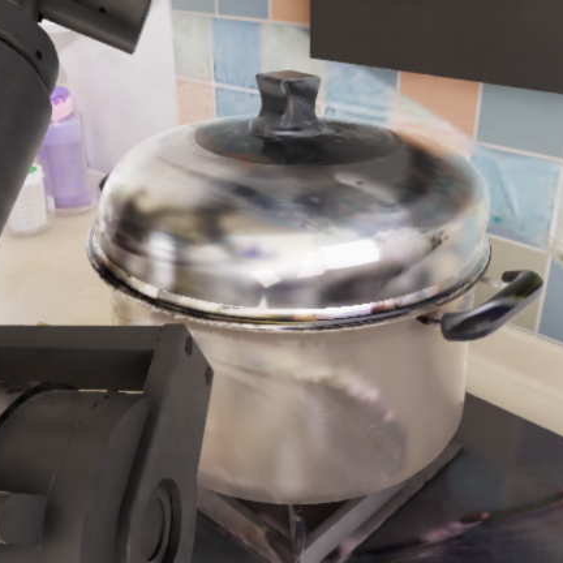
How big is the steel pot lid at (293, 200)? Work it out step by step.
Actual size ≈ 26.4 cm
Endpoints: (99, 200), (489, 200)
Apparent size = 489 - 99 = 390 px
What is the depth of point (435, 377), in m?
0.481
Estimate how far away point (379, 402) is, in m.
0.457
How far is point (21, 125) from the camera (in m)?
0.274
